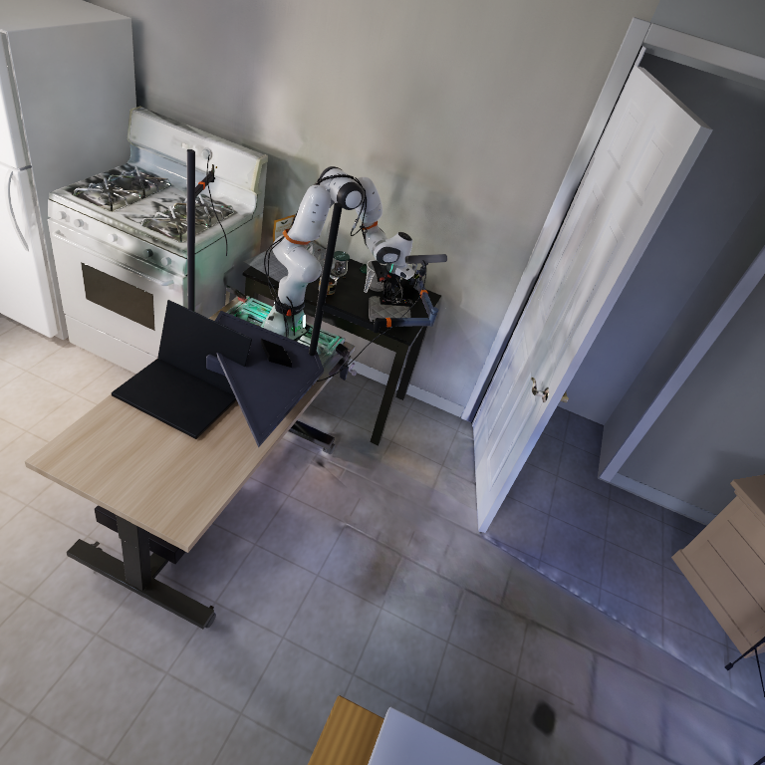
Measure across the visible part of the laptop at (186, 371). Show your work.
Actual span ≈ 40.6 cm
Edges: (161, 421), (213, 320)
Apparent span = √((213 − 161)² + (421 − 320)²) = 114 px
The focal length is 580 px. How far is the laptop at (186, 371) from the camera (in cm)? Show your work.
Depth = focal length × actual span / apparent span = 580 × 40.6 / 114 = 206.6 cm
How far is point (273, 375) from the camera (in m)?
2.147
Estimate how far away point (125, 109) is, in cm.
294.9
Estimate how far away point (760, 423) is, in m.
2.848
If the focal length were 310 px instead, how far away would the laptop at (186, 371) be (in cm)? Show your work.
Depth = focal length × actual span / apparent span = 310 × 40.6 / 114 = 110.4 cm
